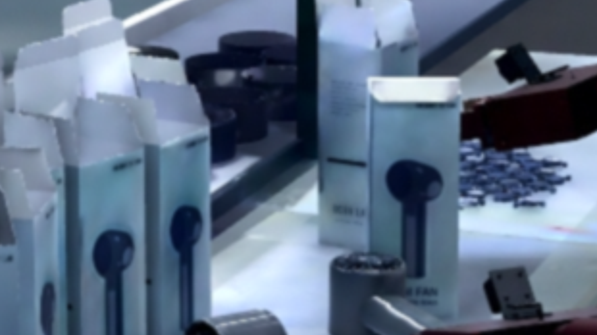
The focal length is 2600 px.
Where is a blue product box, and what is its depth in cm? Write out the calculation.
Location: (413, 106)
Edges: (365, 197), (457, 197)
Size in pixels = 457 - 365 = 92 px
True size ≈ 7.1 cm
Depth = focal length * true size / size in pixels = 2600 * 7.1 / 92 = 200.7 cm
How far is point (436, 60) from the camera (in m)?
2.956
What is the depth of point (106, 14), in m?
2.012
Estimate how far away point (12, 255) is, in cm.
159.8
